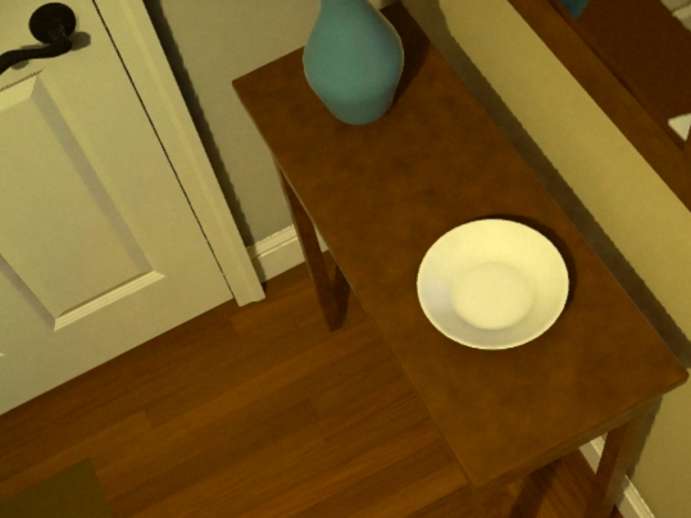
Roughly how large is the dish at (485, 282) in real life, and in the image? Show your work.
Actual size ≈ 17.5 cm
Edge pixels: (417, 284), (567, 284)
Size in the image = 567 - 417 = 150 px
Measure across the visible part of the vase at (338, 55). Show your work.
Actual size ≈ 12.8 cm
Edge pixels: (305, 44), (399, 75)
Size in the image = √((399 - 305)² + (75 - 44)²) = 99 px
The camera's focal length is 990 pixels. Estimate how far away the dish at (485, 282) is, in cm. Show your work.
Distance from the camera = focal length · actual size / size in the image = 990 · 17.5 / 150 = 115.5 cm
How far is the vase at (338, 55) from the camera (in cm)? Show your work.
Distance from the camera = focal length · actual size / size in the image = 990 · 12.8 / 99 = 128.0 cm
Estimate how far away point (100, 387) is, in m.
2.110
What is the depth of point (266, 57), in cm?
164.7
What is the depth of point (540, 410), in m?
1.125
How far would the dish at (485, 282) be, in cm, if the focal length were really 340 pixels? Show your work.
Distance from the camera = focal length · actual size / size in the image = 340 · 17.5 / 150 = 39.7 cm
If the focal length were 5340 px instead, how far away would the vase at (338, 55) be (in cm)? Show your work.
Distance from the camera = focal length · actual size / size in the image = 5340 · 12.8 / 99 = 690.4 cm
